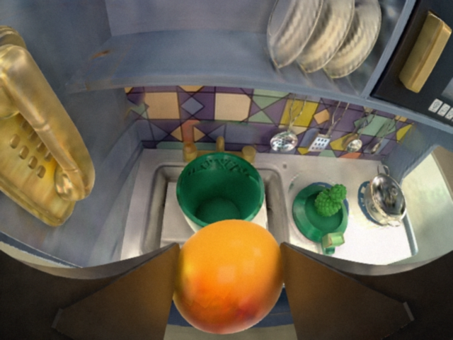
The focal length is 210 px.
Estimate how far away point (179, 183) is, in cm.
22.7
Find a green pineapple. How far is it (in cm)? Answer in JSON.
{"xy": [333, 195], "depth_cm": 26.9}
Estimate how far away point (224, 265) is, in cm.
8.9
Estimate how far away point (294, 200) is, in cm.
32.2
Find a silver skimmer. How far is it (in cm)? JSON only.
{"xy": [287, 137], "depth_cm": 33.0}
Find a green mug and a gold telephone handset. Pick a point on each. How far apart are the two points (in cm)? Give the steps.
Green mug: pixel (221, 197), depth ≈ 32.5 cm
Gold telephone handset: pixel (59, 134), depth ≈ 8.5 cm
Difference in the image plane ≈ 10.2 cm
Depth difference = 32.5 − 8.5 = 24.0 cm
Distance = √(difference in the image plane² + depth difference²) = √(10.2² + 24.0²) = 26.1 cm
